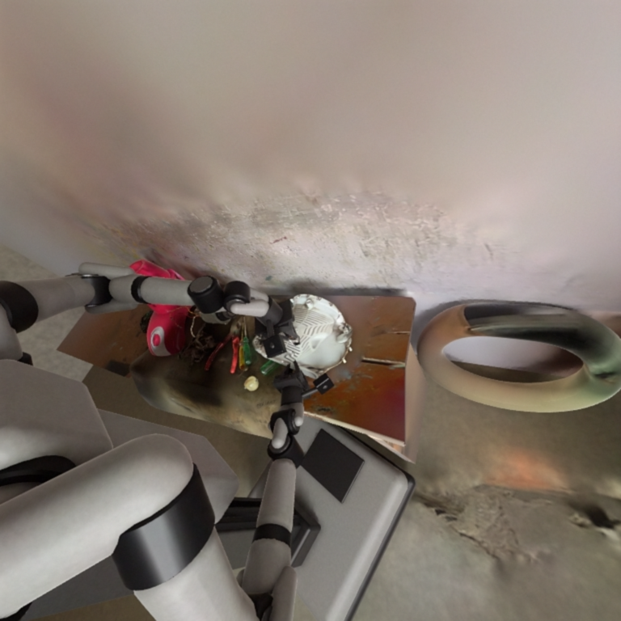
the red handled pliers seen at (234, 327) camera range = 104.0 cm.
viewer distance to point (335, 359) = 78.0 cm.
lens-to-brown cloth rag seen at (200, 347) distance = 107.2 cm.
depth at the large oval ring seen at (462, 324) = 75.1 cm.
